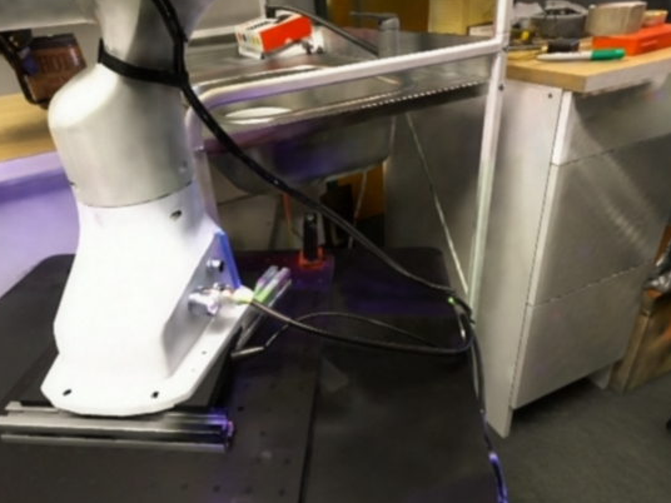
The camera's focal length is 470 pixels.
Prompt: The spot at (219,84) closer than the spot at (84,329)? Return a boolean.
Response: false

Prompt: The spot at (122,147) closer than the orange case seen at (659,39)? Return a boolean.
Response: true

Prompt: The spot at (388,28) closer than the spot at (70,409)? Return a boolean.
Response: false

